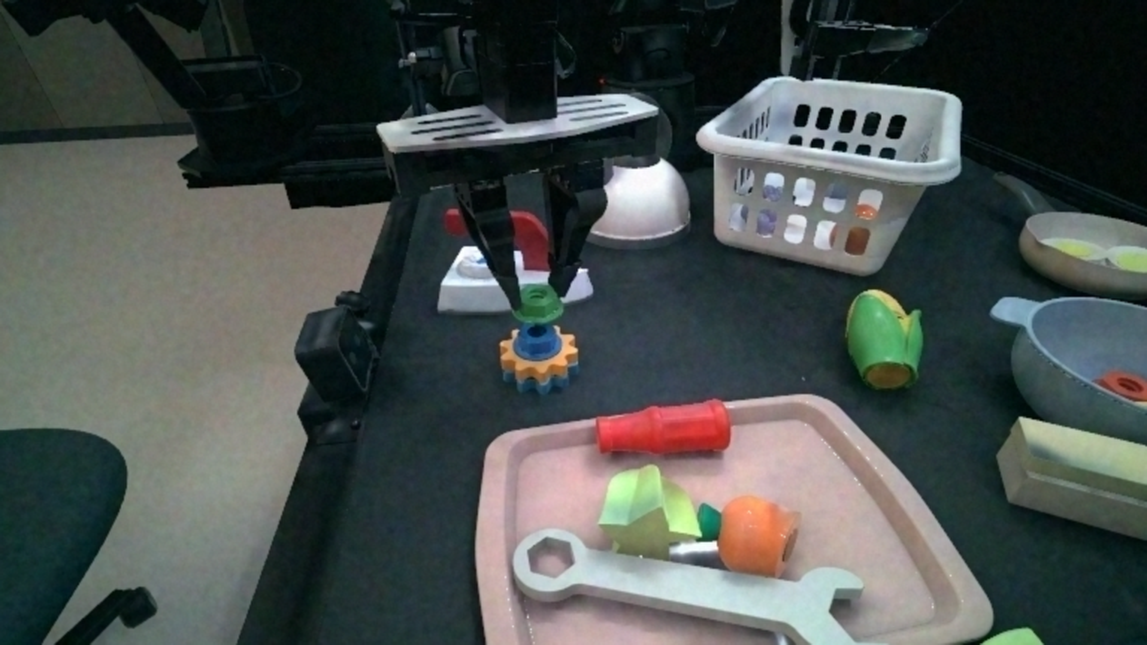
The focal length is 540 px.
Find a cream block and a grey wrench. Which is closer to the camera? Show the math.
Cream block: pixel (1111, 472), depth ≈ 26.3 cm
Grey wrench: pixel (680, 587), depth ≈ 23.8 cm
Compare the depths: 23.8 < 26.3
Answer: grey wrench
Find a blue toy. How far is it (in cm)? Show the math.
Pixel: (541, 344)
Opposite edges: (513, 341), (562, 344)
Apparent size = √((562 - 513)² + (344 - 341)²) = 49 px
Real size ≈ 3.3 cm
Distance = focal length · real size / apparent size = 540 · 3.3 / 49 = 36.4 cm
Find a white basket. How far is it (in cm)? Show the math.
Pixel: (731, 153)
Opposite edges: (714, 165), (927, 185)
Apparent size = √((927 - 714)² + (185 - 165)²) = 214 px
Real size ≈ 16.2 cm
Distance = focal length · real size / apparent size = 540 · 16.2 / 214 = 40.9 cm
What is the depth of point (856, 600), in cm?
24.5
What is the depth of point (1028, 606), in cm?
24.5
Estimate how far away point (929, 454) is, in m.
0.317
